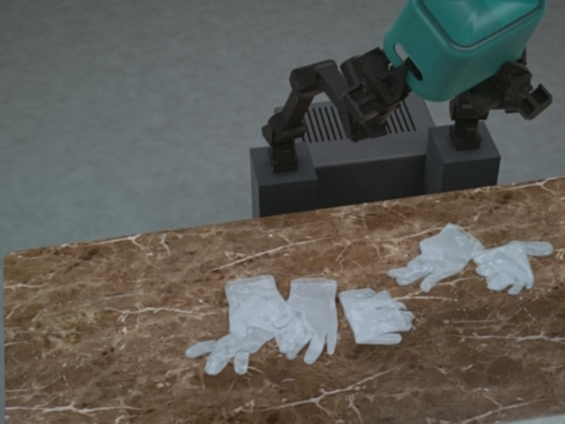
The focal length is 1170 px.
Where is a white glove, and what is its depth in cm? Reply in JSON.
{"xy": [316, 302], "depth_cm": 243.2}
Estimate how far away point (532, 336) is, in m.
2.359
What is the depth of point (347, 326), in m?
2.386
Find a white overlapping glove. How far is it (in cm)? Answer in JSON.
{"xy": [247, 310], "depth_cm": 240.4}
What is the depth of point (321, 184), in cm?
293.8
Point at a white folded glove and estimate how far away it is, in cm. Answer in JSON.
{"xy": [506, 266], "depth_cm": 248.9}
